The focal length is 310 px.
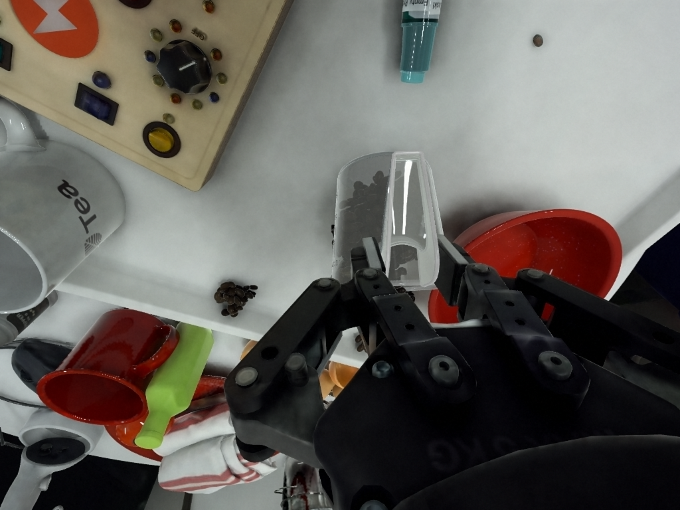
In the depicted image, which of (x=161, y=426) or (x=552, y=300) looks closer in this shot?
(x=552, y=300)

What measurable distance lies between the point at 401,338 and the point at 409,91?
203 millimetres

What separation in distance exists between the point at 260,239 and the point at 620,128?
0.31m

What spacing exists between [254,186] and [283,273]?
9.3cm

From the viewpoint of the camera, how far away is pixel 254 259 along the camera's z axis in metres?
0.30

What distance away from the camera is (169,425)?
1.324 feet

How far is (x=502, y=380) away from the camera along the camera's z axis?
0.255 feet

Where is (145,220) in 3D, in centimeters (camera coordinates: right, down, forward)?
(-16.9, -3.0, 26.9)

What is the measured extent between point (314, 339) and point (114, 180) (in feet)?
0.79

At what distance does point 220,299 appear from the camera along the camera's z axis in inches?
12.29

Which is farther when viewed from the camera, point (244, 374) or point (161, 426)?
point (161, 426)

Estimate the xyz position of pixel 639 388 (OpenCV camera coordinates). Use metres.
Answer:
(0.072, 0.032, 0.075)

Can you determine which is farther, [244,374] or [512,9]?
[512,9]

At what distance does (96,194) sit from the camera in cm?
22.5

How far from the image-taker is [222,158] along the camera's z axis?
0.24 meters

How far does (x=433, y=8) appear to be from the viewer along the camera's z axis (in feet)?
0.59

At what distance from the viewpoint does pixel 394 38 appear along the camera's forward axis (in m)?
0.21
